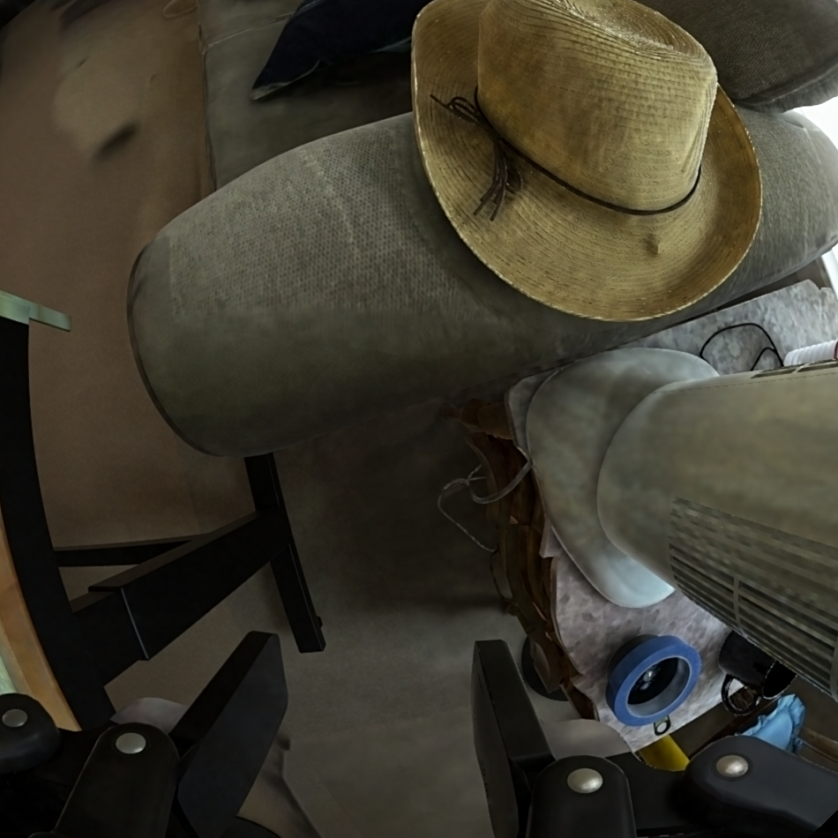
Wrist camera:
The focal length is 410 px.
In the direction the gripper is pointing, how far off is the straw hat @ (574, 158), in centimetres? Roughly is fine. 11 centimetres
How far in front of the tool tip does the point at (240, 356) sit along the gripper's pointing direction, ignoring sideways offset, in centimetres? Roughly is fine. 18 centimetres
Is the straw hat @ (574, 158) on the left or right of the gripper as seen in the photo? right
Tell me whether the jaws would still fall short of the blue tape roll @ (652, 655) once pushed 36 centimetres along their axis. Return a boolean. false
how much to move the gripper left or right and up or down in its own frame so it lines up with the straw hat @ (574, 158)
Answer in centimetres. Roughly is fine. right 10 centimetres and up 20 centimetres
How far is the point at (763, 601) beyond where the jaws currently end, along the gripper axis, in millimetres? 36 millimetres
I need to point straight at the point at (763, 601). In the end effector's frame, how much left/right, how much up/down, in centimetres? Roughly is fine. right 15 centimetres and down 2 centimetres
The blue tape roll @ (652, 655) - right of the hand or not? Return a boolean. true
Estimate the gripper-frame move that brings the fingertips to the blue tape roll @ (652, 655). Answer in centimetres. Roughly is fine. right 24 centimetres, down 19 centimetres and forward 23 centimetres
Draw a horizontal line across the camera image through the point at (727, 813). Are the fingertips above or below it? above
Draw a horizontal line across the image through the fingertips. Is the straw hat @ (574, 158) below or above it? above
